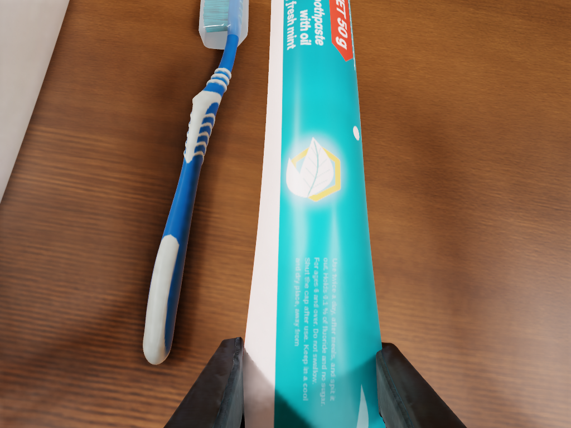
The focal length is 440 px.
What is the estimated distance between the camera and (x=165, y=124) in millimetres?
204

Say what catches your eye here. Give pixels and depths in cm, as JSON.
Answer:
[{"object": "teal toothpaste tube", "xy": [322, 377], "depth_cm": 8.6}]

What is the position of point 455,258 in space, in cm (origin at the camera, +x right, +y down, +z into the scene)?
(7.3, 1.9, 19.0)

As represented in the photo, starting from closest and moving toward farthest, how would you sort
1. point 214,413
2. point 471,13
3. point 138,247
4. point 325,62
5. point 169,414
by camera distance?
1. point 214,413
2. point 325,62
3. point 169,414
4. point 138,247
5. point 471,13

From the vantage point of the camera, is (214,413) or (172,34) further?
(172,34)

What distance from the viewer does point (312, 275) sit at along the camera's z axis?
0.289 ft

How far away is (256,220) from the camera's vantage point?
0.623 ft

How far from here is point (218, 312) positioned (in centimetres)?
17.5

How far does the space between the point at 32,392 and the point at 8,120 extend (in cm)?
10.9

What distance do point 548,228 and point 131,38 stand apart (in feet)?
0.717

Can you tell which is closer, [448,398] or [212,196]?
[448,398]

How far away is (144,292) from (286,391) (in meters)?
0.106

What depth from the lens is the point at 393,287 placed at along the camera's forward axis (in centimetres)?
18.3

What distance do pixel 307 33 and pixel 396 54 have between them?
0.464ft

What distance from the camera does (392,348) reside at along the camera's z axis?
9.4 centimetres

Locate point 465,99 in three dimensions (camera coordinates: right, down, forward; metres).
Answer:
(0.090, -0.057, 0.221)

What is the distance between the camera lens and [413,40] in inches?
9.14

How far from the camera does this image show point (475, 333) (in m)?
0.179
